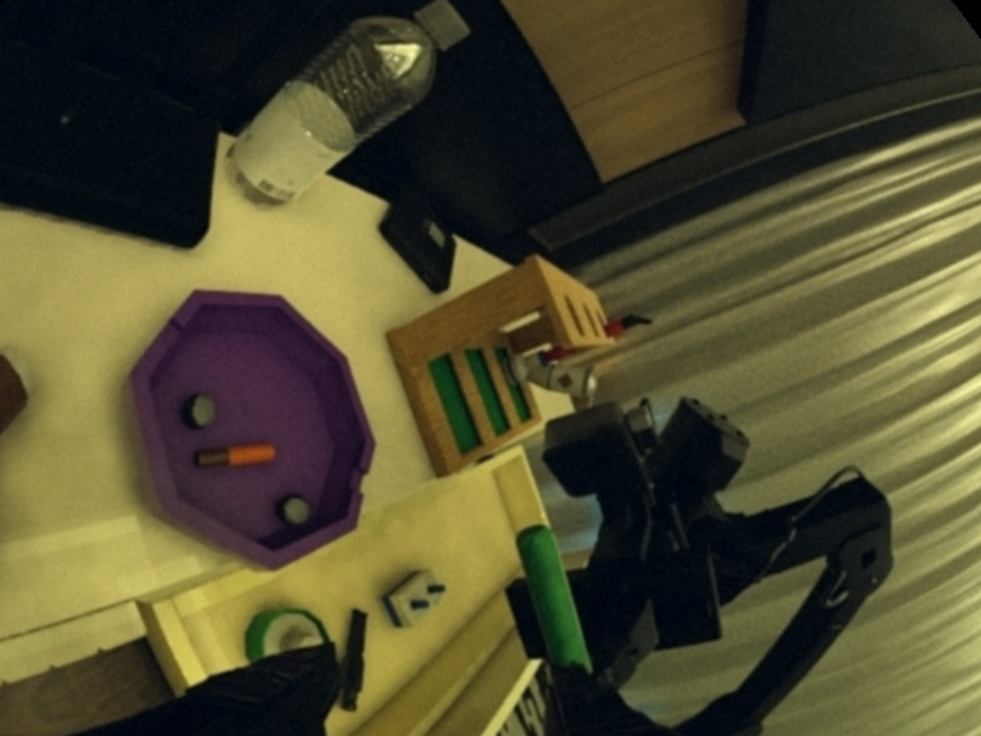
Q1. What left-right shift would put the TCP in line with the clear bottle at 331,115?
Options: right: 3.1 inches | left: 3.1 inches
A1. left: 3.1 inches

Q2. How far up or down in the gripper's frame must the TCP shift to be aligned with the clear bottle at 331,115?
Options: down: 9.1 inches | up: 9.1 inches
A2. up: 9.1 inches

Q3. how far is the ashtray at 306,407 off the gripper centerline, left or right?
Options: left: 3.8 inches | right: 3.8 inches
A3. left: 3.8 inches

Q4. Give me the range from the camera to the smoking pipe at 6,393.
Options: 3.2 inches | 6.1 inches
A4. 3.2 inches

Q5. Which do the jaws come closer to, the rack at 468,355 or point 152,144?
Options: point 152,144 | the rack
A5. point 152,144

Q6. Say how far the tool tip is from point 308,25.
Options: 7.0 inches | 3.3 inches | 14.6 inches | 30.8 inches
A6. 14.6 inches

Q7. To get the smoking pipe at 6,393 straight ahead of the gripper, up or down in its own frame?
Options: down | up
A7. up

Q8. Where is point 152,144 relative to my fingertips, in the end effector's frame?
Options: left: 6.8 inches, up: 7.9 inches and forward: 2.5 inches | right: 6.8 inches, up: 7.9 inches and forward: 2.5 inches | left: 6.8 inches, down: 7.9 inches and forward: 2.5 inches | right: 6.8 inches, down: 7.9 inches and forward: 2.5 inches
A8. left: 6.8 inches, up: 7.9 inches and forward: 2.5 inches

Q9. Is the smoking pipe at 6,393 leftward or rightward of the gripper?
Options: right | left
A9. left

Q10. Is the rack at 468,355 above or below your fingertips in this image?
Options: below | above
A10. above

